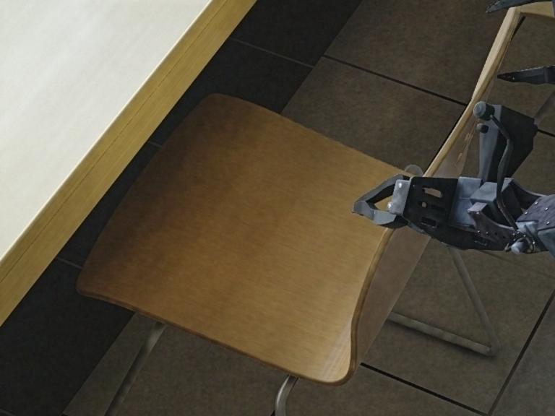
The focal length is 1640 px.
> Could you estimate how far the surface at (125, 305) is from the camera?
2.14 m
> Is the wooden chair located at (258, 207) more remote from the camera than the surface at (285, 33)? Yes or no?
no
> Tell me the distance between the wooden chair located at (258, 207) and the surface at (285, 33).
0.93 m
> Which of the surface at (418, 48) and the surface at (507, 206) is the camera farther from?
the surface at (418, 48)
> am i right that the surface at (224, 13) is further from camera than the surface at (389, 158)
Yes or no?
no
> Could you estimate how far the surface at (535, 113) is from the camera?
2.96 m
